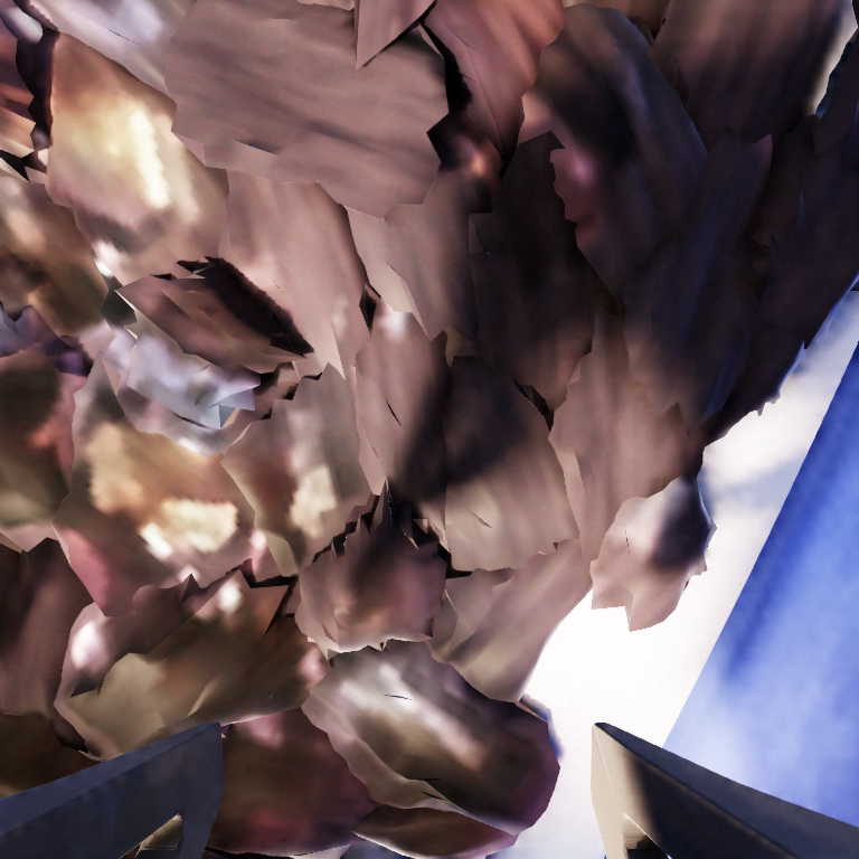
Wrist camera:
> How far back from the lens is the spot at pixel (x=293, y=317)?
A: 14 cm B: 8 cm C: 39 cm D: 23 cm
A
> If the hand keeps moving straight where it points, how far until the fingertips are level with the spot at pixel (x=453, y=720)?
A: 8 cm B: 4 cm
B
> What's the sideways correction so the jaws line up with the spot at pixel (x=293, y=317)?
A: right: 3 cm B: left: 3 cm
B
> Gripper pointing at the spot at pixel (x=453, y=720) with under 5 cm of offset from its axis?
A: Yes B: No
A
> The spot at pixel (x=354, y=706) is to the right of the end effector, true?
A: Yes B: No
B
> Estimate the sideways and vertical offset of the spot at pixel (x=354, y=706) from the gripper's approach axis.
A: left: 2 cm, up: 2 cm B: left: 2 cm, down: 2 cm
B
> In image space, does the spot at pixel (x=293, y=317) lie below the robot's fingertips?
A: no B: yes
A
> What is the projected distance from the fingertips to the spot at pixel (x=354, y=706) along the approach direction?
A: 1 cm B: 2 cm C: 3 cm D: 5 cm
D
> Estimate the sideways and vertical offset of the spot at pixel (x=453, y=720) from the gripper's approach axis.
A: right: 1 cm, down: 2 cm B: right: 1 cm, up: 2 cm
A
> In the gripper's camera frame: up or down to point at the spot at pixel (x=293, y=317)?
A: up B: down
A
